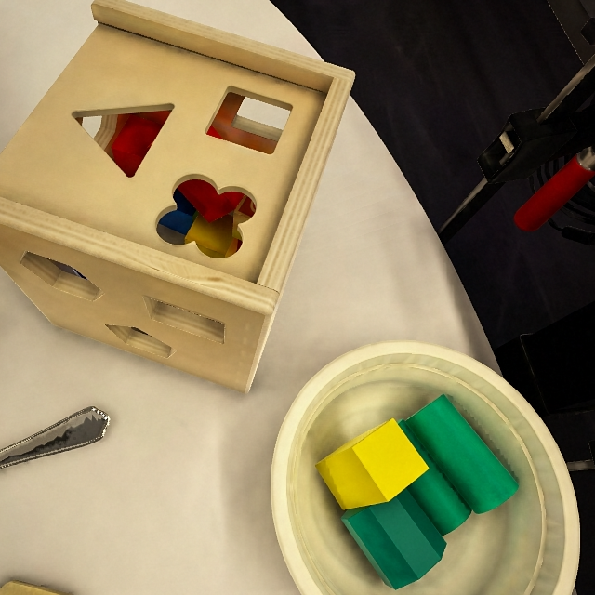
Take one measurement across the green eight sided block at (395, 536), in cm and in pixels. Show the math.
True size: about 3.9 cm
Edges: (366, 556), (426, 515)
Apparent size = sqrt((426 - 366)^2 + (556 - 515)^2) = 73 px
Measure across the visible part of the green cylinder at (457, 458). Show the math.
True size: about 2.8 cm
Edges: (442, 470), (482, 440)
Apparent size = sqrt((482 - 442)^2 + (470 - 440)^2) = 50 px
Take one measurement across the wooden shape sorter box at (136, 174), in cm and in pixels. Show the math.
True size: about 18.5 cm
Edges: (81, 335), (189, 20)
Apparent size = sqrt((189 - 81)^2 + (335 - 20)^2) = 333 px
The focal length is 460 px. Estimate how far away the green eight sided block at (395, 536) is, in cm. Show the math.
Distance from the camera = focal length * true size / apparent size = 460 * 3.9 / 73 = 24.6 cm
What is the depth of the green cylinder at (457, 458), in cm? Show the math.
Distance from the camera = focal length * true size / apparent size = 460 * 2.8 / 50 = 25.8 cm
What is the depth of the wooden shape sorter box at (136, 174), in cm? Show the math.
Distance from the camera = focal length * true size / apparent size = 460 * 18.5 / 333 = 25.6 cm
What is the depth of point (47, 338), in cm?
30.8
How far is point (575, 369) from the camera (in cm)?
38.7
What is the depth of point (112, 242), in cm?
18.0
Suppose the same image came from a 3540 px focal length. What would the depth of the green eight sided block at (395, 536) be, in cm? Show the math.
Distance from the camera = focal length * true size / apparent size = 3540 * 3.9 / 73 = 189.1 cm
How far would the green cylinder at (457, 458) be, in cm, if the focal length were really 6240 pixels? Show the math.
Distance from the camera = focal length * true size / apparent size = 6240 * 2.8 / 50 = 349.4 cm
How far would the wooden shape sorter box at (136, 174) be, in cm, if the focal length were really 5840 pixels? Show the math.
Distance from the camera = focal length * true size / apparent size = 5840 * 18.5 / 333 = 324.4 cm
